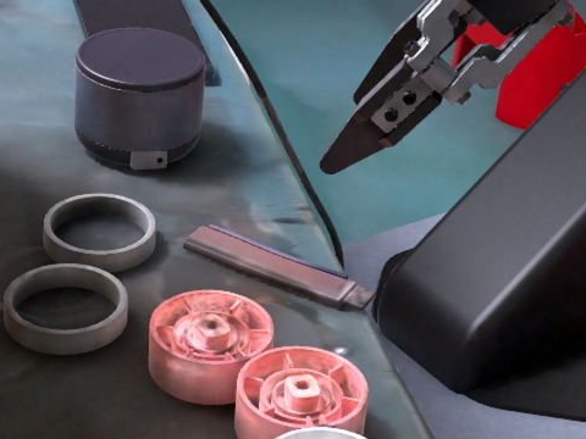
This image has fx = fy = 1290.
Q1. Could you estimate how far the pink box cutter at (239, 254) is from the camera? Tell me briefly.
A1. Maybe 65.4cm.

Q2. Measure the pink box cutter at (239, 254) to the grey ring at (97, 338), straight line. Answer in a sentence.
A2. The distance is about 10.1cm.

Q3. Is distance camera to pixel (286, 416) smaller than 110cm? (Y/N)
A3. Y.

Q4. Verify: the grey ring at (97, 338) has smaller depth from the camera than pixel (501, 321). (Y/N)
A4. Y.

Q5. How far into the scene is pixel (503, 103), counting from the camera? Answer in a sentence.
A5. The camera is 229.3cm from pixel (503, 103).

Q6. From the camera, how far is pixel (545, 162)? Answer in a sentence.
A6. Its depth is about 117.4cm.

